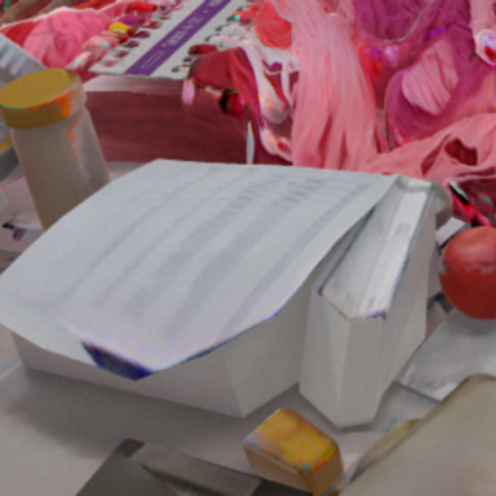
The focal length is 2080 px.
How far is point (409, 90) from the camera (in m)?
1.314
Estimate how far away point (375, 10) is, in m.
1.370
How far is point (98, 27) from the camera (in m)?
1.542
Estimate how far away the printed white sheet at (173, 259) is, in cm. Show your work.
True size ≈ 20.6 cm
Edge pixels: (27, 340), (335, 170)
Apparent size = √((335 - 27)² + (340 - 170)²) = 352 px
Distance from the camera = focal length × true size / apparent size = 2080 × 20.6 / 352 = 121.7 cm
